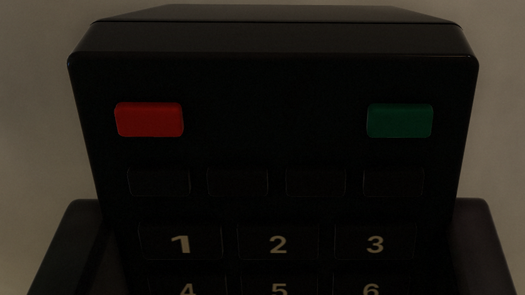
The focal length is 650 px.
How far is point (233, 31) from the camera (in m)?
0.074
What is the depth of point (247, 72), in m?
0.071
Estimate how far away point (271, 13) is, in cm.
8.1
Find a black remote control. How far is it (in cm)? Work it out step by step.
Pixel: (240, 156)
Opposite edges: (86, 149), (464, 149)
Size in pixels = 464 − 86 = 378 px
Real size ≈ 4.4 cm
Depth = focal length × real size ÷ size in pixels = 650 × 4.4 ÷ 378 = 7.6 cm
